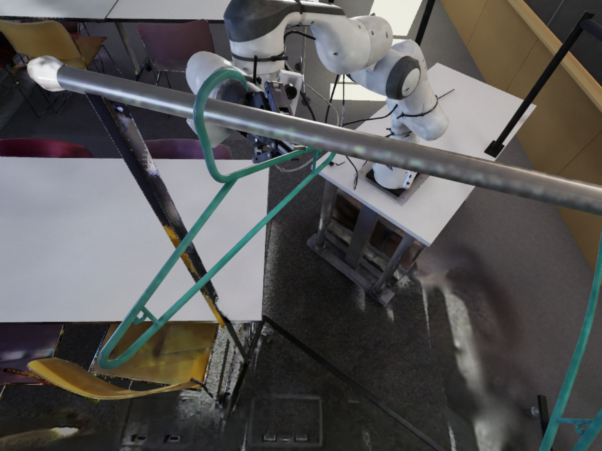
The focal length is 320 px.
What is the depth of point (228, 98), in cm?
48.5
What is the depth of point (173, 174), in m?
1.414
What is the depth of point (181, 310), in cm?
107.3
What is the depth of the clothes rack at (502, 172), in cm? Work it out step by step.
Actual size: about 2.4 cm
Edge pixels: (401, 168), (407, 142)
Apparent size = sqrt((407 - 401)^2 + (168 - 142)^2) = 27 px
Depth = focal length * actual size / apparent size = 320 * 2.4 / 27 = 28.4 cm
